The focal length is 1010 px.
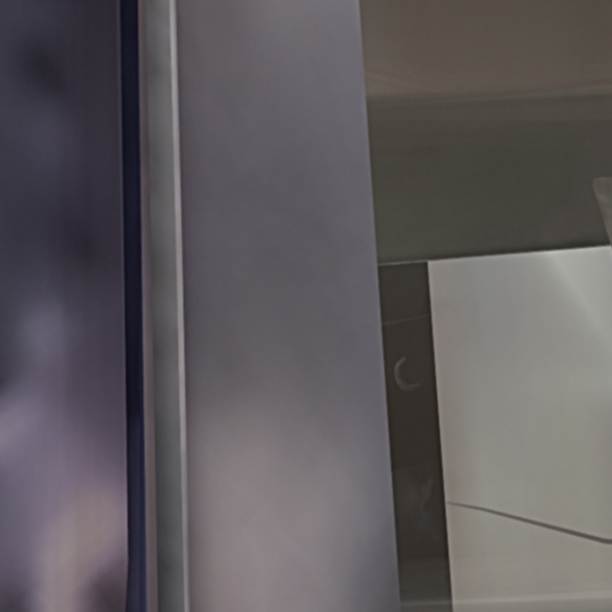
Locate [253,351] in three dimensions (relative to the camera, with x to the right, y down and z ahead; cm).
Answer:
(-0.5, 0.4, 9.6)

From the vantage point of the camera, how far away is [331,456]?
0.103 m

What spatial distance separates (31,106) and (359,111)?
0.044 meters

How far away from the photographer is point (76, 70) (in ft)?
0.287

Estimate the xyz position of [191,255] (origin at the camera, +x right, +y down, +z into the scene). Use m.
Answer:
(-0.010, -0.005, 0.091)

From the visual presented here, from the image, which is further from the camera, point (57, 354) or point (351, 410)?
point (351, 410)

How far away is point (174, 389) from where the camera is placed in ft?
0.267

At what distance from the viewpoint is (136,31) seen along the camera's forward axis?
0.095 meters

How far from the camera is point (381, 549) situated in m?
0.108

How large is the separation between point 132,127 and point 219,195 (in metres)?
0.010

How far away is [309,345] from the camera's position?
103 mm

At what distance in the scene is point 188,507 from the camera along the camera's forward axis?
87 mm

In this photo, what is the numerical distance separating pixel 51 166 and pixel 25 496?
0.027 metres

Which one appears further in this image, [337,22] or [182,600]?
[337,22]

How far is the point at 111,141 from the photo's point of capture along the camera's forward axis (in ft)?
0.296

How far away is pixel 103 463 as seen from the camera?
3.43 inches

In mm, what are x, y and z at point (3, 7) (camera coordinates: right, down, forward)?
(-25, -24, 82)

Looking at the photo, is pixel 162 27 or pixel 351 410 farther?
pixel 351 410
